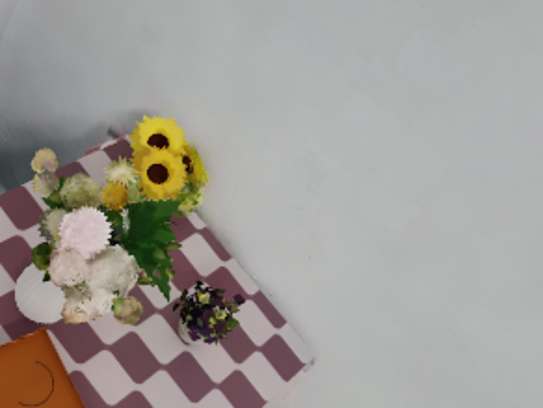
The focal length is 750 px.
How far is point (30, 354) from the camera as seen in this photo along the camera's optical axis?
1153mm

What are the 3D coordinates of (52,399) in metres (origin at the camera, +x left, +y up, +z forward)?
(0.345, -0.306, 1.135)

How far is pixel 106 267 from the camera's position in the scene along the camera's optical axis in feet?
3.337

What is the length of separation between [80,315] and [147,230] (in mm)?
158

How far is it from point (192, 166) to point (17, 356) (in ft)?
1.822

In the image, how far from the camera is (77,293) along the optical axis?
100.2cm

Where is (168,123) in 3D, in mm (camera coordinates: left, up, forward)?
(210, 160, 1479)

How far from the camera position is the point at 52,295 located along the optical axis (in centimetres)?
119.4

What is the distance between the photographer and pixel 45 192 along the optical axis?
41.67 inches

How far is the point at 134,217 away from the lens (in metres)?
1.092

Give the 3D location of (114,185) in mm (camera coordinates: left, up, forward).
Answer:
(238, 28, 1097)

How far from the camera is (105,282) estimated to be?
1.015 meters

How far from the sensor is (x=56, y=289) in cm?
118.8

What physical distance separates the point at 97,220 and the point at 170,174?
1.431ft

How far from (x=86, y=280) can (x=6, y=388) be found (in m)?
0.252

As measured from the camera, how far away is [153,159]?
4.713 feet

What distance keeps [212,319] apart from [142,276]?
0.681ft
